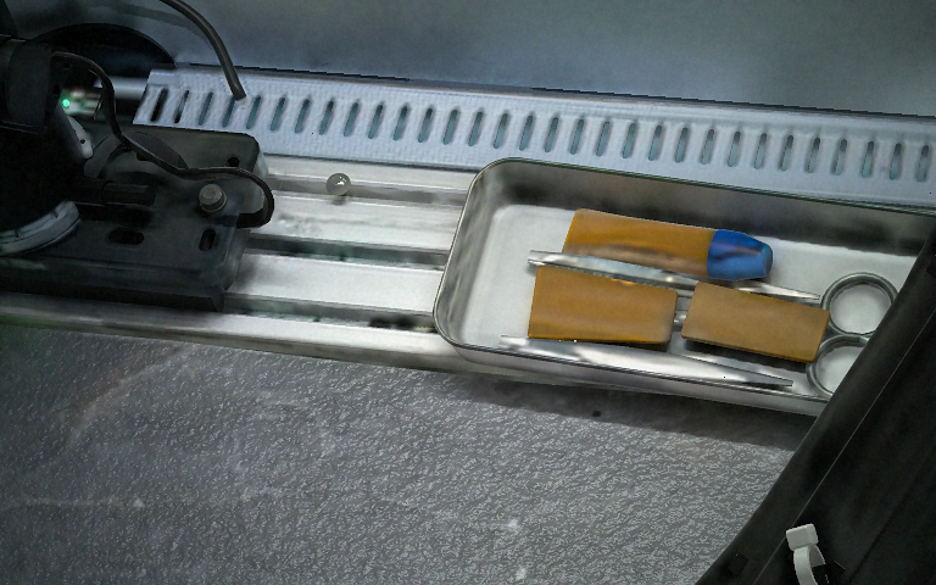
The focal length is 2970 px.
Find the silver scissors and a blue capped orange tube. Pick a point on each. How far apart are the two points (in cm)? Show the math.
Silver scissors: pixel (811, 377), depth ~ 113.7 cm
Blue capped orange tube: pixel (755, 257), depth ~ 115.2 cm
Difference across the image ~ 5.0 cm
Depth difference = 115.2 - 113.7 = 1.5 cm
Total distance = sqrt(difference across the image**2 + depth difference**2) = sqrt(5.0**2 + 1.5**2) = 5.2 cm
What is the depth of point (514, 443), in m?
1.158
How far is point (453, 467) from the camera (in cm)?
115.8
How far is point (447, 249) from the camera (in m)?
1.212
